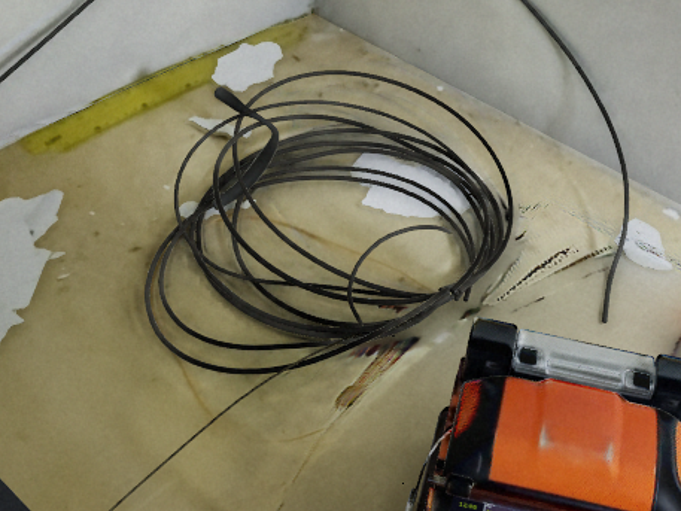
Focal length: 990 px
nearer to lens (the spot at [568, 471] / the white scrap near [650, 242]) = The spot at [568, 471]
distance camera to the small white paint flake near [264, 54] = 955 mm
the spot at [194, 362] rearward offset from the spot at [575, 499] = 165 mm
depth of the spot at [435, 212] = 788 mm
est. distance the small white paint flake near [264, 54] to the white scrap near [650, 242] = 411 mm
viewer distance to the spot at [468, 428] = 495 mm
